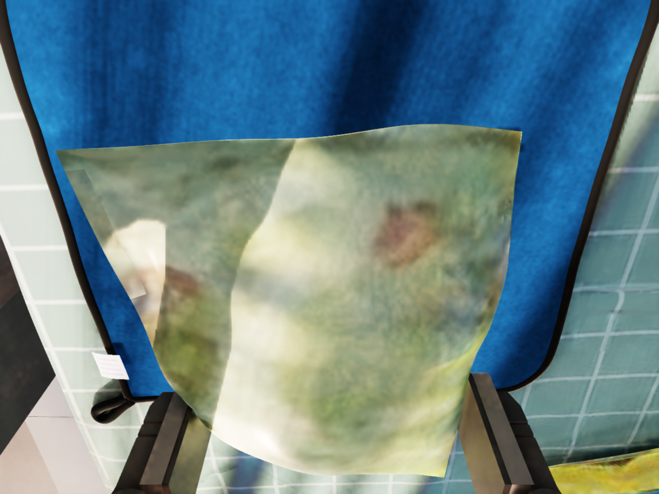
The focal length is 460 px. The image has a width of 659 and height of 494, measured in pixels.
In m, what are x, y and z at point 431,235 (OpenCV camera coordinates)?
(0.021, -0.002, 0.093)

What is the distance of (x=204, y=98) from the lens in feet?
0.740

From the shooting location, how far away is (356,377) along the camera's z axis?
10.4 cm

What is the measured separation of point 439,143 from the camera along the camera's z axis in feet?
0.296

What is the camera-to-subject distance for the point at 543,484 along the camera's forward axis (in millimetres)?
108

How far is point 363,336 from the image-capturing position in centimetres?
9.9

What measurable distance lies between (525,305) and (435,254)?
219 mm

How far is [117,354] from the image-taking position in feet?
1.002

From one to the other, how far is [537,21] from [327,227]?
0.181 metres

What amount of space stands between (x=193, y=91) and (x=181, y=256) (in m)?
0.153

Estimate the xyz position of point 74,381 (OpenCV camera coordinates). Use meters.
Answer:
(-0.180, 0.095, 0.325)

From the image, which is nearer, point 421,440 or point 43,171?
point 421,440

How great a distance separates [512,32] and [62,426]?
154.2 cm

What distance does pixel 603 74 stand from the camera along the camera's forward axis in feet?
0.721

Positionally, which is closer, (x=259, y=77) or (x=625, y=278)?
(x=259, y=77)

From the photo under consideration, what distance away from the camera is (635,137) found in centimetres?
24.3

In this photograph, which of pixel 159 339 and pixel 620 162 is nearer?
pixel 159 339
